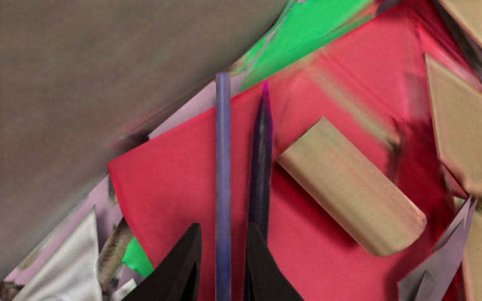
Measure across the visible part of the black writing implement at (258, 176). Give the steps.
True span: about 1.1 cm
Edges: (249, 176), (271, 178)
Span in pixels = sqrt((271 - 249)^2 + (178 - 176)^2) = 22 px
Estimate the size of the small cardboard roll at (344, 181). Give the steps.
True span: about 6.9 cm
Edges: (299, 136), (408, 245)
Span in pixels = sqrt((408 - 299)^2 + (245 - 136)^2) = 154 px
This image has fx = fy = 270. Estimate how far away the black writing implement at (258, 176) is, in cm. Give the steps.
Distance = focal length * true span / span in pixels = 270 * 1.1 / 22 = 13.5 cm
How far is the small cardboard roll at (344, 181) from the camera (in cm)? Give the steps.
Distance = focal length * true span / span in pixels = 270 * 6.9 / 154 = 12.1 cm
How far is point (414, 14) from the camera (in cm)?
17.9
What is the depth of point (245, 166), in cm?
15.6
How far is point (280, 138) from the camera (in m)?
0.16
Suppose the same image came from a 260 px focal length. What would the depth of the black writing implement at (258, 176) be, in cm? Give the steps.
Distance = focal length * true span / span in pixels = 260 * 1.1 / 22 = 13.0 cm
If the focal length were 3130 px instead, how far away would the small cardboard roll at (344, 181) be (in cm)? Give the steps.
Distance = focal length * true span / span in pixels = 3130 * 6.9 / 154 = 140.2 cm
